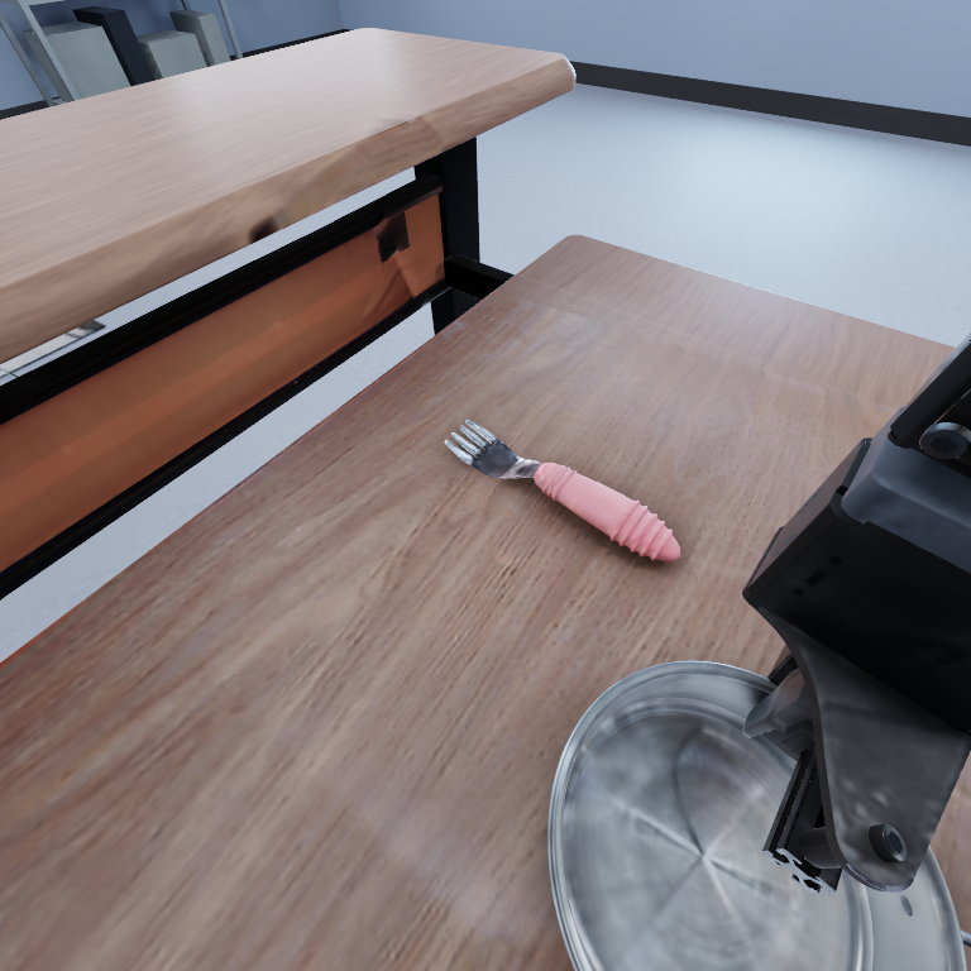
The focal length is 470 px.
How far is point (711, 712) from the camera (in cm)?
16.8
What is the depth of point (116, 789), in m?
0.172
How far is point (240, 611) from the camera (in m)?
0.213
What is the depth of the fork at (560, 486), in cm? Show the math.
Physical size ≈ 12.2 cm
Edge pixels: (473, 440), (680, 550)
Apparent size = √((680 − 473)² + (550 − 440)²) = 234 px
Depth = focal length × physical size / apparent size = 470 × 12.2 / 234 = 24.5 cm
